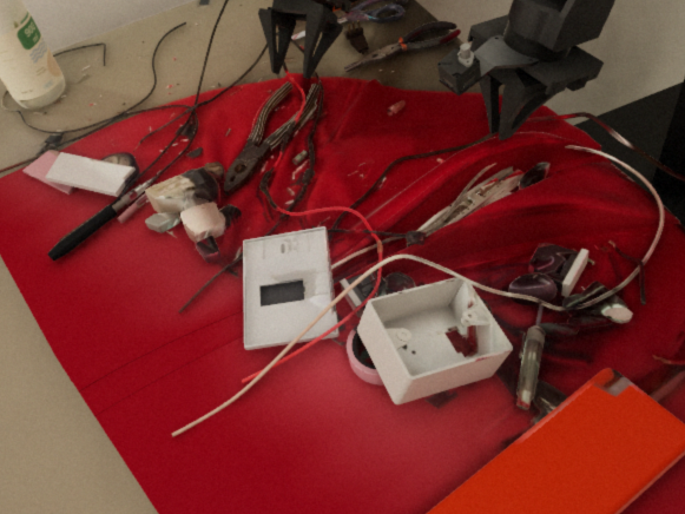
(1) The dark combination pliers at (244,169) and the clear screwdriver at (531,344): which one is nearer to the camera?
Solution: clear screwdriver
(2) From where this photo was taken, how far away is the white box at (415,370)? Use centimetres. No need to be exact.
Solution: 55
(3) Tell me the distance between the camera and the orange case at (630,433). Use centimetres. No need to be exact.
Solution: 50
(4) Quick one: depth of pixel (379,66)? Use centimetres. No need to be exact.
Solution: 87
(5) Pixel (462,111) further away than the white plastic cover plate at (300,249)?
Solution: yes
